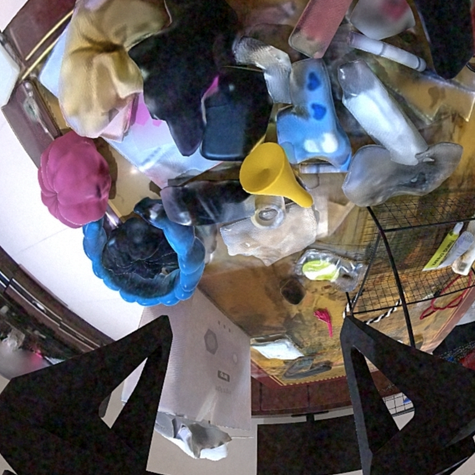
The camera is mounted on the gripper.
Compute the displacement from the fingertips to the slim white tube located at (x=378, y=46) in the end-effector frame. Tell me briefly.
Answer:
3.9 in right, 6.7 in up and 4.1 in forward.
Compute the displacement from the fingertips to the golden crumpled fabric located at (x=104, y=66) in the end-effector frame. Tell me briefly.
Answer:
4.4 in left, 5.7 in up and 3.1 in forward.
Compute the displacement from the fingertips to the pink ribbed ball in the end-effector frame. Tell me briefly.
Answer:
6.9 in left, 2.4 in up and 5.0 in forward.
